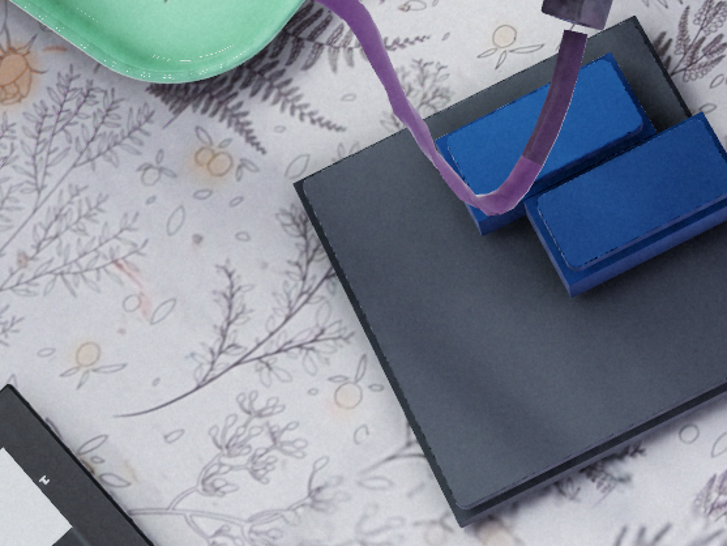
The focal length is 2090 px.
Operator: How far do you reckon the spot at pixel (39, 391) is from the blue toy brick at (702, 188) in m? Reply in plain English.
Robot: About 0.229m apart.
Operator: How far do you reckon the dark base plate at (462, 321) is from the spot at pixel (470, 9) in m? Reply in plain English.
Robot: About 0.116m apart.
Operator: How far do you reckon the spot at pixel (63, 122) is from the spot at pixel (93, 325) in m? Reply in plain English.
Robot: About 0.075m apart.
